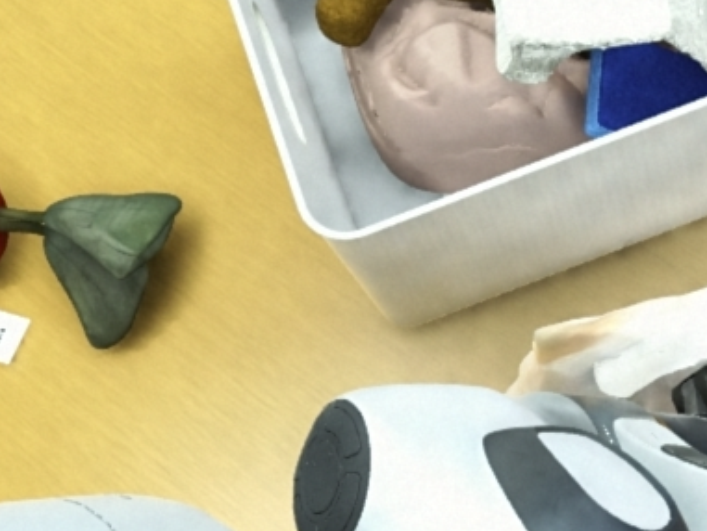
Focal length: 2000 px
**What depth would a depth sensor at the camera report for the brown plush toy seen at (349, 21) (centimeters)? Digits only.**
118.5

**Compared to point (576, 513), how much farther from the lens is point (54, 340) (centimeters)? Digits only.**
46.9

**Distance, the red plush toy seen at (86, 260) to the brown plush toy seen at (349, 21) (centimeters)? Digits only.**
22.2

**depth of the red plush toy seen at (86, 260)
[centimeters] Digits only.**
124.1

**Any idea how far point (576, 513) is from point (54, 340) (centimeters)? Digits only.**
54.6

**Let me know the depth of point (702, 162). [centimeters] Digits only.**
111.8

